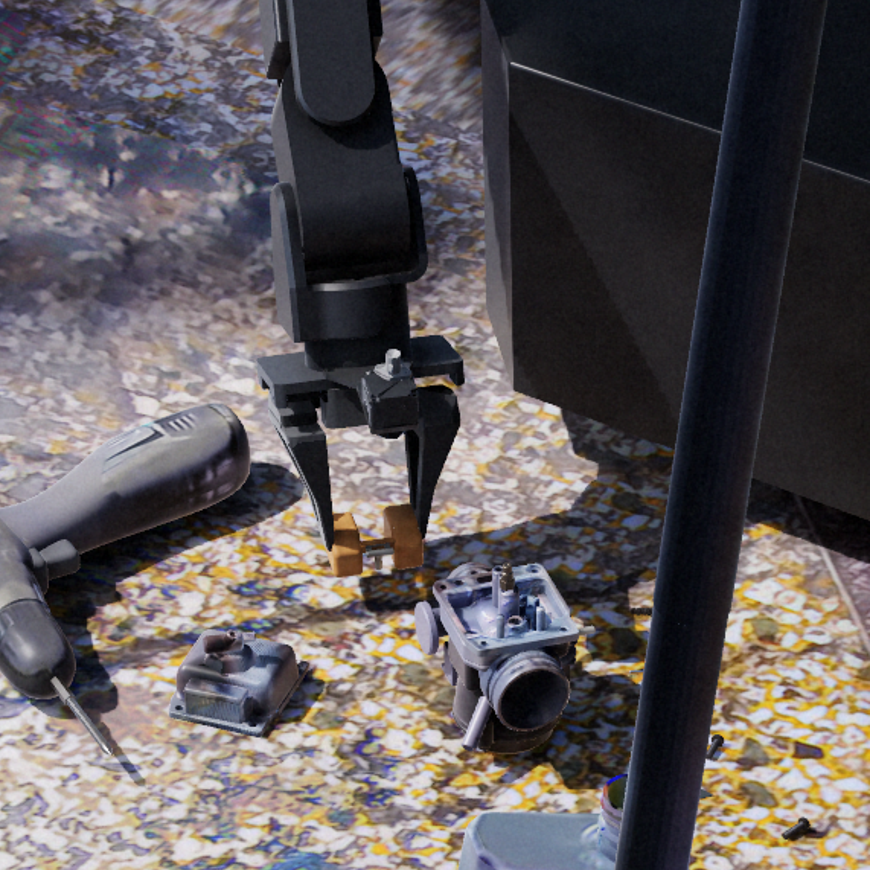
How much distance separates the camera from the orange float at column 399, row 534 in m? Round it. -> 3.3 meters
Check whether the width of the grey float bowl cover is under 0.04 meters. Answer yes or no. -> no
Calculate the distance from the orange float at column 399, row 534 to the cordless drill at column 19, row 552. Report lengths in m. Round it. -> 0.2 meters
